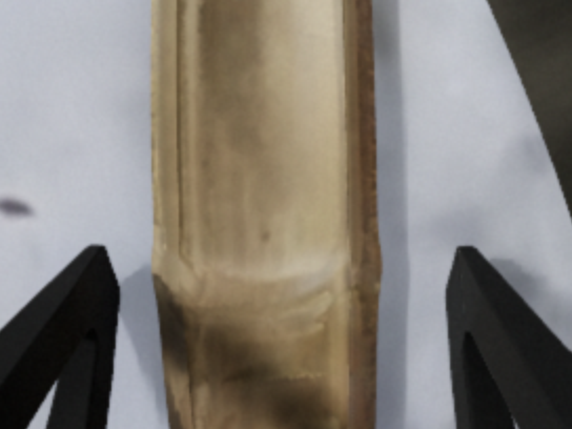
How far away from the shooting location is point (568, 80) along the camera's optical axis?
4.05 inches

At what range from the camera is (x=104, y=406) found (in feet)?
0.33

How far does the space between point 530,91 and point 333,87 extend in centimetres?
3.8

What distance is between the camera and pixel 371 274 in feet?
0.34

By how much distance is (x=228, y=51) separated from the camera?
4.05 inches

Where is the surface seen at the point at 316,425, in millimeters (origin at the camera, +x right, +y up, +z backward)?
(6, -40, -108)

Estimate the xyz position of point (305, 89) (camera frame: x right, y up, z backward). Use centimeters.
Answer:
(0.3, 2.2, -10.3)

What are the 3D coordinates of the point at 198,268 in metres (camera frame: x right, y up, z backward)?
(-0.015, -0.009, -0.104)

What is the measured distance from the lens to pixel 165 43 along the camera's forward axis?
101mm

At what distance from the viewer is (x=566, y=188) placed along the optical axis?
0.10 meters

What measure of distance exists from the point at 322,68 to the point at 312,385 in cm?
5.7

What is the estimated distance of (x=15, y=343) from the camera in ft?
0.24

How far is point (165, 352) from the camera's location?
108 mm

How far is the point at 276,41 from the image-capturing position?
10.3 centimetres

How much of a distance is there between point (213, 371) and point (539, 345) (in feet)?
0.19
